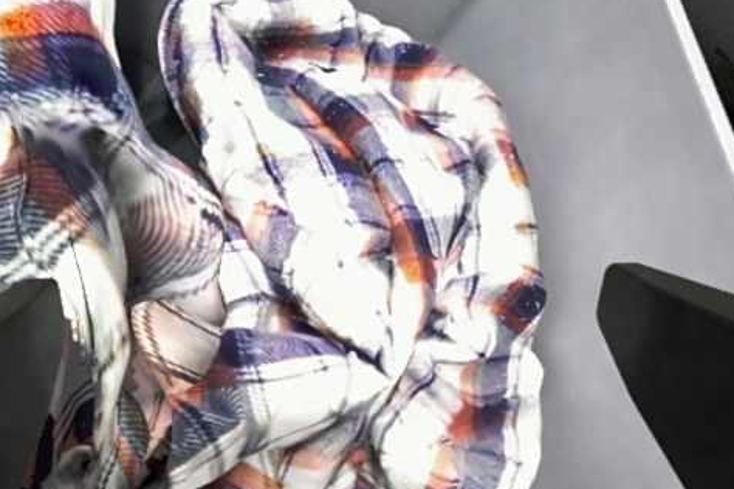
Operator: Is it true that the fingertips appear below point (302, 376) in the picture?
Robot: No.
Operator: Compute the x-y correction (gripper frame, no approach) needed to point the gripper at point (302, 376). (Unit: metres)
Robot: Shift 0.008 metres right and 0.136 metres down.
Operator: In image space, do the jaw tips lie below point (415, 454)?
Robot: No.
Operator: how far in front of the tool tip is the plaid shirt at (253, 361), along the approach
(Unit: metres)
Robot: Looks like 0.178 metres.
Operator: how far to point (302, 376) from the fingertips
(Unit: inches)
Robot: Around 8.6 inches to point (302, 376).
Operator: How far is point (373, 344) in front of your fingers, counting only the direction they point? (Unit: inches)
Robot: About 8.0 inches.
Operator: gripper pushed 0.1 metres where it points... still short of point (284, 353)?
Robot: Yes
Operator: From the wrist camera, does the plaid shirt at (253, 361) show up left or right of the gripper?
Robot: Left, that's it.
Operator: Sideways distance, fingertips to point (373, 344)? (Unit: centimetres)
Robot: Roughly 4.6 centimetres right for point (373, 344).
